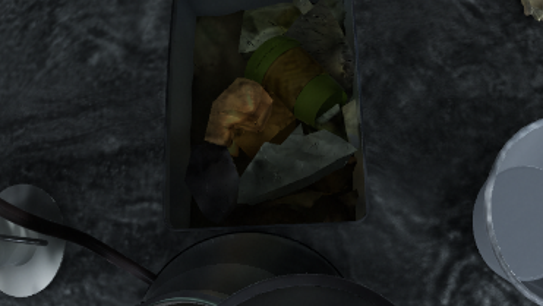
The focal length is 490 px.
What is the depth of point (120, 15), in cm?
37.1
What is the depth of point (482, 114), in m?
0.353
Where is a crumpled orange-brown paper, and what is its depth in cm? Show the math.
Pixel: (243, 103)
Opposite edges: (212, 143), (263, 89)
Size in the image = sqrt((263 - 212)^2 + (143 - 89)^2) = 74 px
Real size: about 8.7 cm
Distance = focal length * real size / size in the image = 490 * 8.7 / 74 = 57.6 cm
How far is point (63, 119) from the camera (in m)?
0.357
